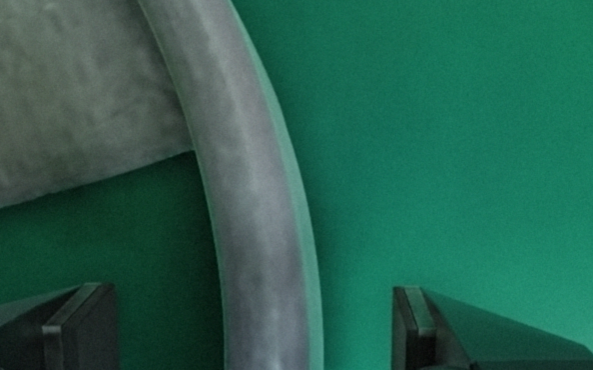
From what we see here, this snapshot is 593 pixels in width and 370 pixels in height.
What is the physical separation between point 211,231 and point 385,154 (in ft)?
0.123

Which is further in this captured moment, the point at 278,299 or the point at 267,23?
the point at 267,23

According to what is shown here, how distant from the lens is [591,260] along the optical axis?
6.09 inches

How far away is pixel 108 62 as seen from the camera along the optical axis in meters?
0.154

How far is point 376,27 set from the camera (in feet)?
0.521

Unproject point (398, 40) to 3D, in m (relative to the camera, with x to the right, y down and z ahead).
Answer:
(0.020, -0.029, 0.159)

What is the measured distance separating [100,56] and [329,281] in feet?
0.204

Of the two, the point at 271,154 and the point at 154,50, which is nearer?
the point at 271,154

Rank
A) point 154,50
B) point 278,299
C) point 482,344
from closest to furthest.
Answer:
point 482,344 < point 278,299 < point 154,50

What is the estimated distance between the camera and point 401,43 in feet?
0.520

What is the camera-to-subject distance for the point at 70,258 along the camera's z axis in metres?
0.159

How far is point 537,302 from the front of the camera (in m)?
0.155

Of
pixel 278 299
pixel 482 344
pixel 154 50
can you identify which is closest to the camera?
pixel 482 344

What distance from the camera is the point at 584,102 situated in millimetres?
156

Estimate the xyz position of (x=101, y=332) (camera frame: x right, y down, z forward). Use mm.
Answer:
(-29, 22, 121)

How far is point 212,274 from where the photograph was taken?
0.517ft

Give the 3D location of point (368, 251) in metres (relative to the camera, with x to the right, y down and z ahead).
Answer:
(0.014, 0.013, 0.157)

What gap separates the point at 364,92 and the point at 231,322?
0.060 meters

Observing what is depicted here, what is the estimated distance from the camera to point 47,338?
4.34 inches

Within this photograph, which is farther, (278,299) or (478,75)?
(478,75)

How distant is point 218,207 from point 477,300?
6.2 centimetres
